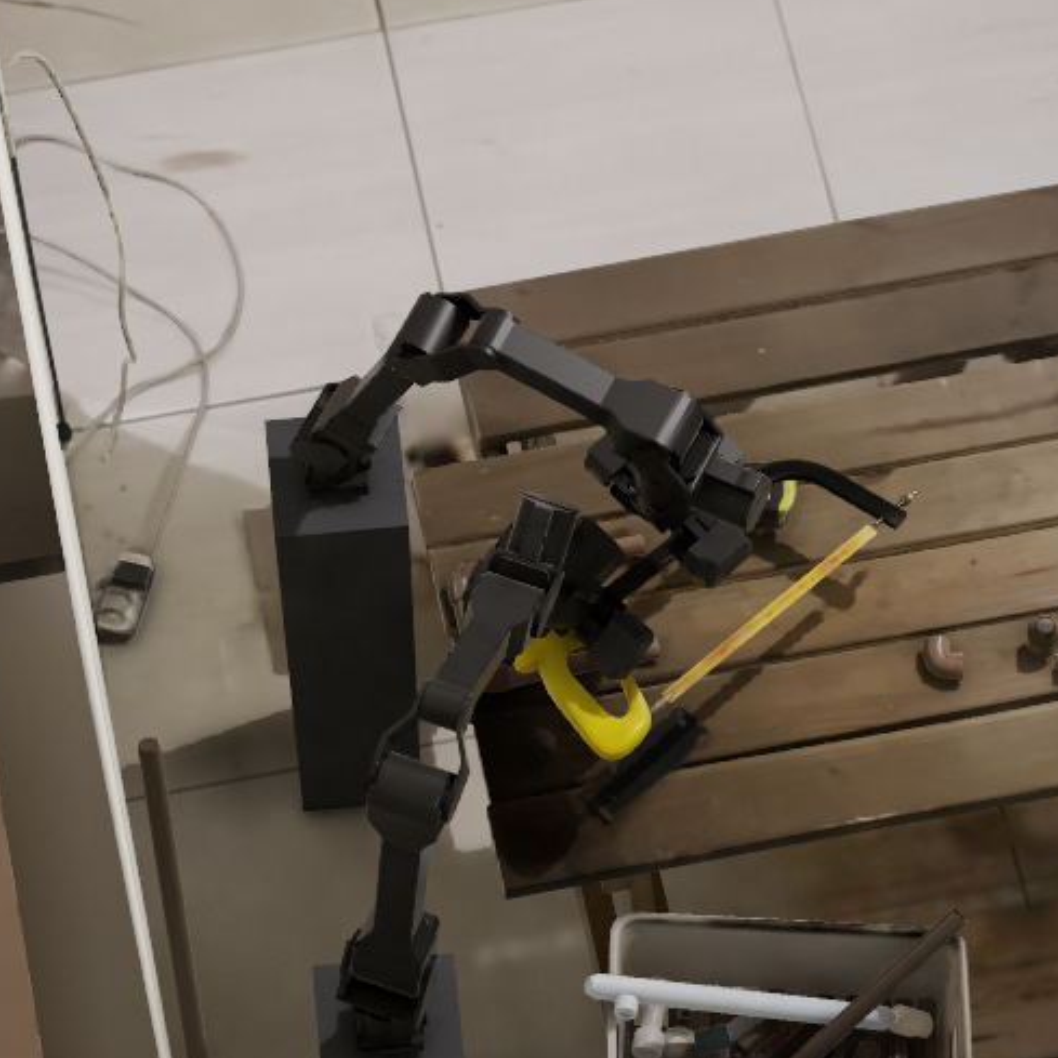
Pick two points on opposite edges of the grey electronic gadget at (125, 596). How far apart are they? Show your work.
Real span ≈ 11.2 cm
Edge pixels: (113, 638), (139, 554)
Apparent span = √((139 - 113)² + (638 - 554)²) = 88 px
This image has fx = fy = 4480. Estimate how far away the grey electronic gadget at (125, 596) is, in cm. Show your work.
Distance = focal length × real span / apparent span = 4480 × 11.2 / 88 = 570.2 cm
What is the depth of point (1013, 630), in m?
4.579
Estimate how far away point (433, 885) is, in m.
5.212
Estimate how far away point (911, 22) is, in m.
5.773
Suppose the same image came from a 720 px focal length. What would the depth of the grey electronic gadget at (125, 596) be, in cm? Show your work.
Distance = focal length × real span / apparent span = 720 × 11.2 / 88 = 91.6 cm
